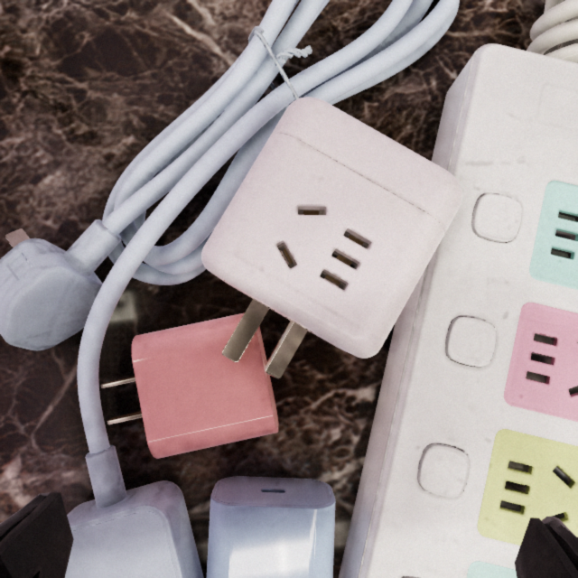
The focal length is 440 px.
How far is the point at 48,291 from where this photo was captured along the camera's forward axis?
0.471 ft

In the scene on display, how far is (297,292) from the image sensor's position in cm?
11.7

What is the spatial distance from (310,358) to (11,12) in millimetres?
186

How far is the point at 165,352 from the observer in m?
0.15

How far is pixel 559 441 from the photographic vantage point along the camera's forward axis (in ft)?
0.47

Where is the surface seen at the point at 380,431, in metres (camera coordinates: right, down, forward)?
(0.032, 0.050, 0.156)

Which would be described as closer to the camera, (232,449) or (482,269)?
(482,269)

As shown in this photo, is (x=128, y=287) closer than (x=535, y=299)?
No

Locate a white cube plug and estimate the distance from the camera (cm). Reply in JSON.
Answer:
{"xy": [375, 222], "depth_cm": 11.9}

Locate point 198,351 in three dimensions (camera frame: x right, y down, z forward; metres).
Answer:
(-0.030, 0.021, 0.146)

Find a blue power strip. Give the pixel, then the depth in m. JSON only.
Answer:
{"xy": [52, 313], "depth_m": 0.150}

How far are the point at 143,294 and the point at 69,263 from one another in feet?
0.10

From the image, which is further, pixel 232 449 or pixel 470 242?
pixel 232 449

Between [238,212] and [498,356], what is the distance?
0.10 m

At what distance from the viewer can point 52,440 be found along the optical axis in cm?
17.0

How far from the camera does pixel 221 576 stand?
0.464 feet

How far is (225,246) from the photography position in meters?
0.12

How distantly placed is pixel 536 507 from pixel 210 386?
111mm

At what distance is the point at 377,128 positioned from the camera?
0.18 meters

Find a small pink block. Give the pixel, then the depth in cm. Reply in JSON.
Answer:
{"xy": [229, 401], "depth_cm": 14.5}
